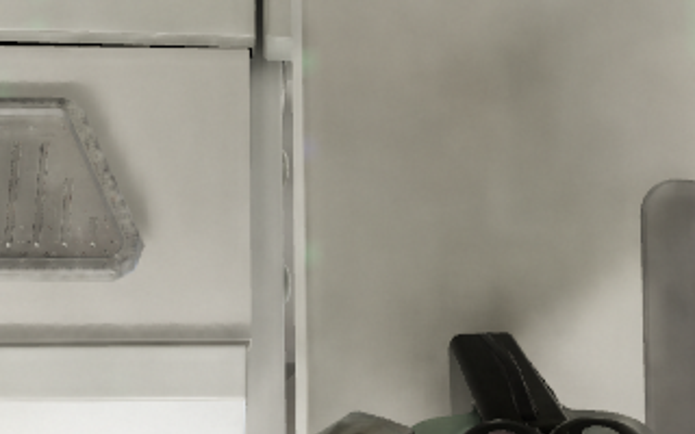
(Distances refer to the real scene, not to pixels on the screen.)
range the point at x=604, y=432 to the point at x=563, y=37 - 112 millimeters
dist the point at x=385, y=328 to the point at x=259, y=200 - 73 millimeters
the point at x=376, y=42 ↔ the point at x=272, y=70 distance - 60 millimeters
the point at x=563, y=37 compared to the point at x=604, y=432, nearer - the point at x=604, y=432
the point at x=259, y=200 z-depth - 240 millimeters
range to the point at x=24, y=11 - 242 millimeters
depth reading for the point at x=376, y=42 - 201 millimeters
further back: the point at x=272, y=70 or the point at x=385, y=328 - the point at x=272, y=70
